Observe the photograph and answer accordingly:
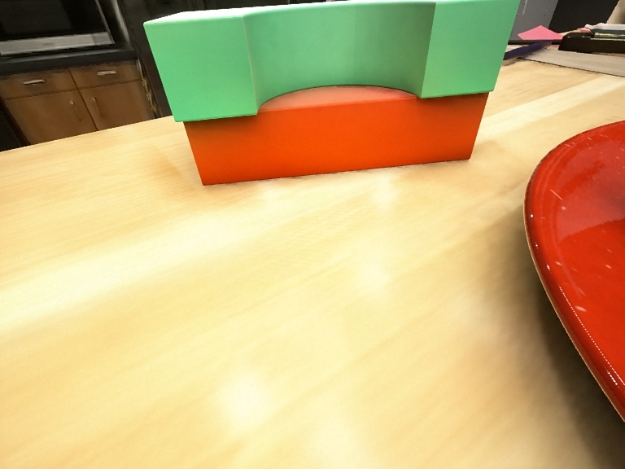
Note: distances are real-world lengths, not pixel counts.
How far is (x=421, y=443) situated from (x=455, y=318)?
0.123 feet

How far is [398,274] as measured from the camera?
10.8 cm

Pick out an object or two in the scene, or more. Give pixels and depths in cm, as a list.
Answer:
- flat rectangular sheet [569, 58]: 35.5 cm
- red block [358, 141]: 15.8 cm
- green arch block [200, 70]: 12.4 cm

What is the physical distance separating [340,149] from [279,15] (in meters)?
0.066

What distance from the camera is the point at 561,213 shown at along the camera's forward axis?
0.090 m

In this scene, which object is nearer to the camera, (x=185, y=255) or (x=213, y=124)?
(x=185, y=255)

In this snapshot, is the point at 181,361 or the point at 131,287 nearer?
the point at 181,361

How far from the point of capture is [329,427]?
0.072 metres

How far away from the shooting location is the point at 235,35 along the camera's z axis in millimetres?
118

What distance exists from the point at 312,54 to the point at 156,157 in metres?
0.117

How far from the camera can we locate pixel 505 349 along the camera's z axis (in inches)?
3.33

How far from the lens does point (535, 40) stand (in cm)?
43.1

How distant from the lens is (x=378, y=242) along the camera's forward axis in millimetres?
122

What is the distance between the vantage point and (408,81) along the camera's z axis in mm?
150

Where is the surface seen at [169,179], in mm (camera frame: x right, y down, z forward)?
(-81, -31, 174)

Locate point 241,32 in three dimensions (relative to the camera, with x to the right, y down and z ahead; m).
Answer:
(-0.027, -0.077, 0.118)

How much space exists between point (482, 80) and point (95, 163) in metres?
0.225

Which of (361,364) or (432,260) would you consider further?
(432,260)
